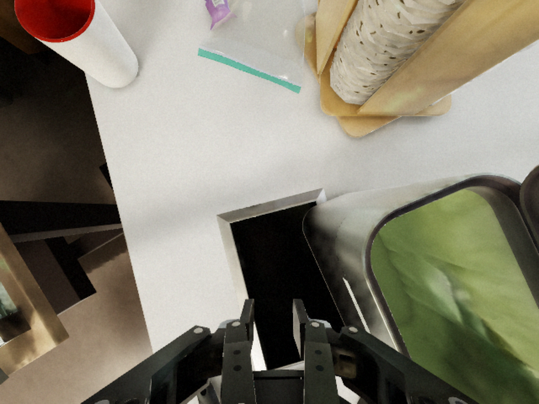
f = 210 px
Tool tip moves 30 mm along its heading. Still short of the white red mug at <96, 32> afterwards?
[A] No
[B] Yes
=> B
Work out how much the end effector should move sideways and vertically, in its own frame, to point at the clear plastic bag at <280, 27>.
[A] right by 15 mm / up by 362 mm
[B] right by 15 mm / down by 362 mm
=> A
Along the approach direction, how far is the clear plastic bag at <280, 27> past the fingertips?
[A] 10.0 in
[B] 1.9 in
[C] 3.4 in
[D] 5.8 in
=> D
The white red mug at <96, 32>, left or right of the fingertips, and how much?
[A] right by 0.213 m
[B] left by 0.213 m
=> B
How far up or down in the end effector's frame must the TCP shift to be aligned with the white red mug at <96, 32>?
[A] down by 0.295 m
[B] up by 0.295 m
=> B
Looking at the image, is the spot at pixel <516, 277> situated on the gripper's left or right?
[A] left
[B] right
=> B
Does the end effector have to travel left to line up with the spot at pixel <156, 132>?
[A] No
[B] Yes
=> B
